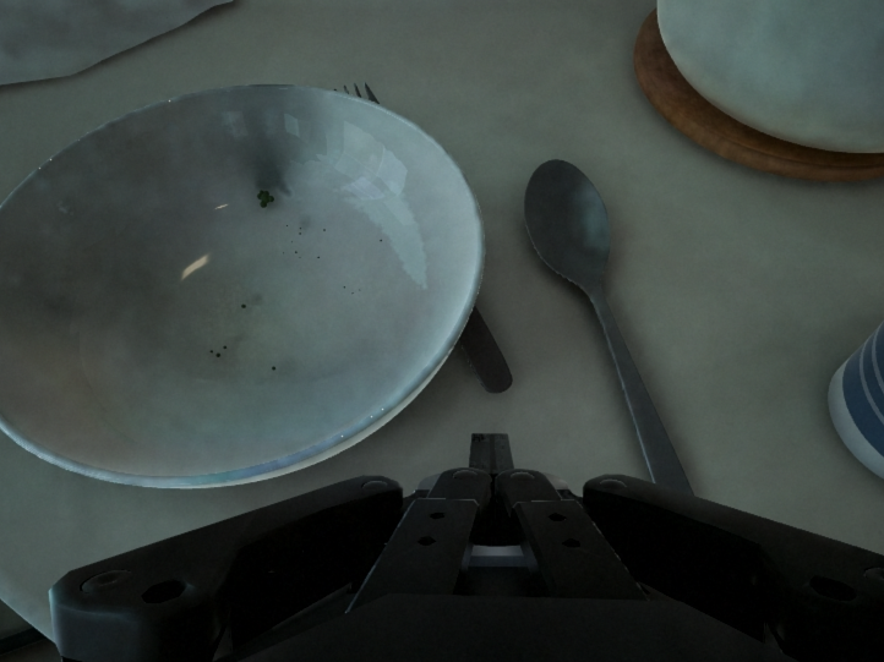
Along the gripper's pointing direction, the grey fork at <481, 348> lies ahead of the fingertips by 0.07 meters.
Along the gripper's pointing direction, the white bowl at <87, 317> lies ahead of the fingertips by 0.06 meters.
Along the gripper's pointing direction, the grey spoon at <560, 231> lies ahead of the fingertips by 0.11 meters.
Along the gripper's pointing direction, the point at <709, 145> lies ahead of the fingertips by 0.15 meters.
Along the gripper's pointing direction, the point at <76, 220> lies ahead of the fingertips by 0.07 meters.
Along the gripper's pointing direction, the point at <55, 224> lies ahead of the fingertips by 0.06 meters.
